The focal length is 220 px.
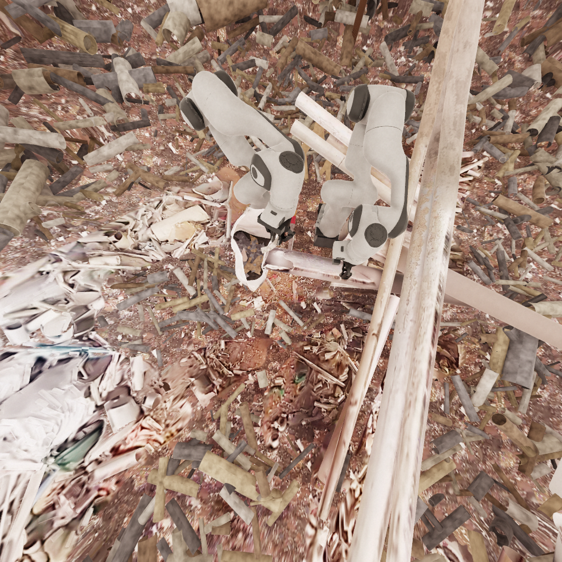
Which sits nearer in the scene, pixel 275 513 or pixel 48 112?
pixel 275 513

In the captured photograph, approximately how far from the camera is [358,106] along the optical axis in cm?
71.4

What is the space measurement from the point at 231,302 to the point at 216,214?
1.929ft

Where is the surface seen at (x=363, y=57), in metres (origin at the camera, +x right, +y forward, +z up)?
(0.636, 1.687, 1.717)

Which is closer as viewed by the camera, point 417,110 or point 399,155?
point 399,155

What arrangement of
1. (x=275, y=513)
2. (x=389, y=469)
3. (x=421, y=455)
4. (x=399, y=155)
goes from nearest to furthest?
1. (x=399, y=155)
2. (x=421, y=455)
3. (x=389, y=469)
4. (x=275, y=513)

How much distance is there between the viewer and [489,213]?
1442mm

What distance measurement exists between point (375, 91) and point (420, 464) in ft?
4.189

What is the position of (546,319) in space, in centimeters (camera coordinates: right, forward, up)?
(128.8, 106.2, -18.7)

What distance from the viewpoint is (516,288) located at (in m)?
1.275

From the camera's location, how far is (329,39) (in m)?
1.673

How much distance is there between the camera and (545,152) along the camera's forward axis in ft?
4.760

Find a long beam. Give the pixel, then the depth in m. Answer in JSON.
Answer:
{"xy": [482, 303], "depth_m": 1.027}

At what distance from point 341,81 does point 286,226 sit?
65.56 inches

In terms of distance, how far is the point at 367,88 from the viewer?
2.296ft

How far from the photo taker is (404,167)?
2.229 ft

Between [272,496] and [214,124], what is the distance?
155.6 centimetres

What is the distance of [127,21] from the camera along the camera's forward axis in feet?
4.862

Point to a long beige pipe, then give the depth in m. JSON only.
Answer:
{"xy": [380, 315], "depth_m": 0.940}
